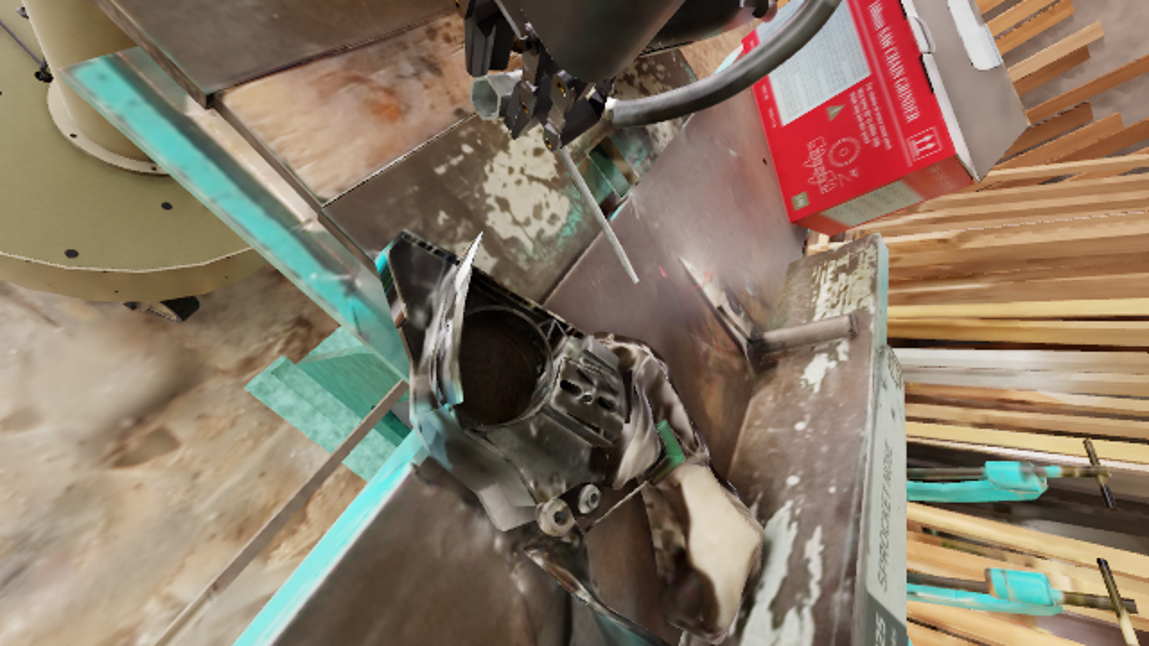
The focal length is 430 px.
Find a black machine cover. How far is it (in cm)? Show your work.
Location: (489, 413)
Endpoints: (380, 278), (599, 480)
Apparent size = sqrt((599 - 380)^2 + (480 - 278)^2) = 298 px
Real size: about 19.6 cm
Depth = focal length * real size / apparent size = 430 * 19.6 / 298 = 28.3 cm
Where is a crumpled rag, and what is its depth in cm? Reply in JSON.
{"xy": [697, 576], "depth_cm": 32.4}
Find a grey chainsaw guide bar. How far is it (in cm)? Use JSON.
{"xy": [884, 476], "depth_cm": 36.6}
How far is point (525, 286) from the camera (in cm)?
33.8
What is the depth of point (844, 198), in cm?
67.5
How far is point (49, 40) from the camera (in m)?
0.478
